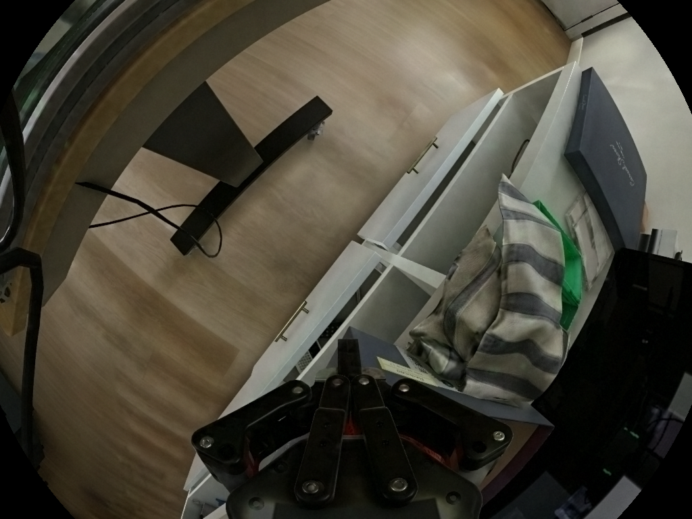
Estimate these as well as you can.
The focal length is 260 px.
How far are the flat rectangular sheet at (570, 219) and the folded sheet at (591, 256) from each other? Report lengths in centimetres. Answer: roughly 9.9 centimetres
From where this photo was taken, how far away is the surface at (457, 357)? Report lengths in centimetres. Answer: roughly 22.4 centimetres
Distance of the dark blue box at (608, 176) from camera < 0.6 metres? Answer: yep
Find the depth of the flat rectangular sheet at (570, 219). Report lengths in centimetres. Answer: roughly 28.3 centimetres
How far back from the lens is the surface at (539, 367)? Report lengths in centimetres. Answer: roughly 19.8 centimetres
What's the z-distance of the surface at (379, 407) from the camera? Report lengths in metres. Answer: roughly 0.093 metres
